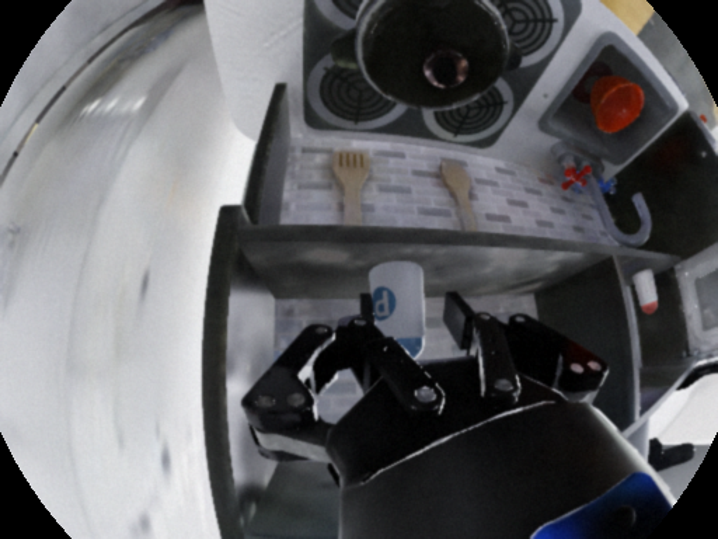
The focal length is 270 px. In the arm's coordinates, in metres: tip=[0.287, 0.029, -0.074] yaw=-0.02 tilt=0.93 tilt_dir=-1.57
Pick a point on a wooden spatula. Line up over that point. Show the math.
Wooden spatula: pixel (352, 170)
Spot straight below the gripper: (404, 271)
Gap right in the picture ≈ -0.032 m
Gap up in the picture ≈ -0.069 m, ignoring height (the point only appears above the landing spot because of the viewpoint)
Picture right, in the arm's axes = (cos(yaw), sin(yaw)) = (cos(-0.02), sin(-0.02)) = (1.000, -0.020)
Picture up, in the arm's axes = (-sin(yaw), cos(yaw)) = (0.020, 1.000)
Move = gap right * picture right + gap up * picture up = -0.032 * (1.000, -0.020) + (-0.069) * (0.020, 1.000) = (-0.033, -0.068) m
Target = tip + move = (0.287, 0.029) + (-0.033, -0.068) = (0.254, -0.039) m
Length of the move = sqrt((-0.033)^2 + (-0.068)^2) = 0.076 m
Lined up before moving (within 0.02 m)? 0.076 >= 0.02, so no
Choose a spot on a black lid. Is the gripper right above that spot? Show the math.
Black lid: pixel (424, 52)
Spot straight below the gripper: (404, 271)
Gap right in the picture ≈ 0.019 m
Gap up in the picture ≈ 0.085 m
Picture right, in the arm's axes = (cos(yaw), sin(yaw)) = (cos(-0.02), sin(-0.02)) = (1.000, -0.020)
Picture up, in the arm's axes = (-sin(yaw), cos(yaw)) = (0.020, 1.000)
Move = gap right * picture right + gap up * picture up = 0.019 * (1.000, -0.020) + 0.085 * (0.020, 1.000) = (0.021, 0.085) m
Target = tip + move = (0.287, 0.029) + (0.021, 0.085) = (0.308, 0.114) m
Length of the move = sqrt(0.021^2 + 0.085^2) = 0.088 m
Lined up (within 0.02 m)? 0.088 >= 0.02, so no
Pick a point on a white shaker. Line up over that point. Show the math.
White shaker: pixel (648, 294)
Spot straight below the gripper: (404, 271)
Gap right in the picture ≈ 0.363 m
Gap up in the picture ≈ -0.043 m
Picture right, in the arm's axes = (cos(yaw), sin(yaw)) = (cos(-0.02), sin(-0.02)) = (1.000, -0.020)
Picture up, in the arm's axes = (-sin(yaw), cos(yaw)) = (0.020, 1.000)
Move = gap right * picture right + gap up * picture up = 0.363 * (1.000, -0.020) + (-0.043) * (0.020, 1.000) = (0.362, -0.050) m
Target = tip + move = (0.287, 0.029) + (0.362, -0.050) = (0.649, -0.021) m
Length of the move = sqrt(0.362^2 + (-0.050)^2) = 0.365 m
Lined up before moving (within 0.02 m)? 0.365 >= 0.02, so no
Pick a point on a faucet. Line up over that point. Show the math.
Faucet: pixel (642, 232)
Spot straight below the gripper: (404, 271)
Gap right in the picture ≈ 0.371 m
Gap up in the picture ≈ -0.025 m, ignoring height (the point only appears above the landing spot because of the viewpoint)
Picture right, in the arm's axes = (cos(yaw), sin(yaw)) = (cos(-0.02), sin(-0.02)) = (1.000, -0.020)
Picture up, in the arm's axes = (-sin(yaw), cos(yaw)) = (0.020, 1.000)
Move = gap right * picture right + gap up * picture up = 0.371 * (1.000, -0.020) + (-0.025) * (0.020, 1.000) = (0.370, -0.032) m
Target = tip + move = (0.287, 0.029) + (0.370, -0.032) = (0.657, -0.003) m
Length of the move = sqrt(0.370^2 + (-0.032)^2) = 0.371 m
Lined up before moving (within 0.02 m)? 0.371 >= 0.02, so no
